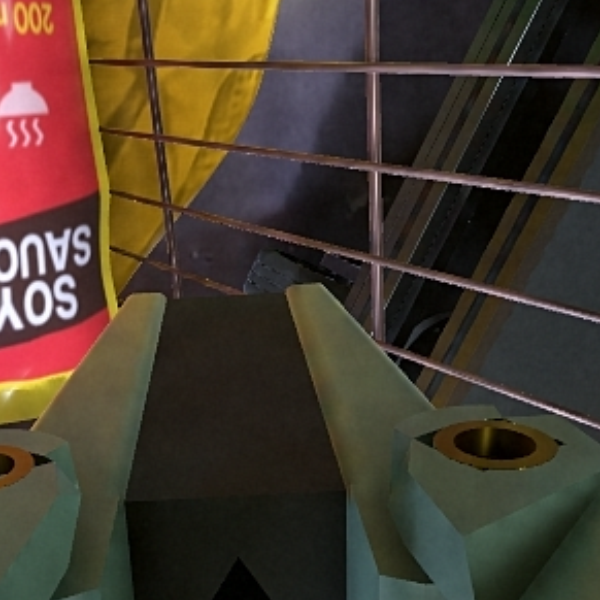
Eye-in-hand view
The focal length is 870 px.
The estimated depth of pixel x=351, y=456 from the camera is 2.2 inches.
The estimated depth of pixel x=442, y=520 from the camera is 1.5 inches.
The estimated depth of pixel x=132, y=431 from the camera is 2.4 inches.
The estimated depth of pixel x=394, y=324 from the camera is 22.6 inches.
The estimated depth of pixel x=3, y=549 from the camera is 1.4 inches.
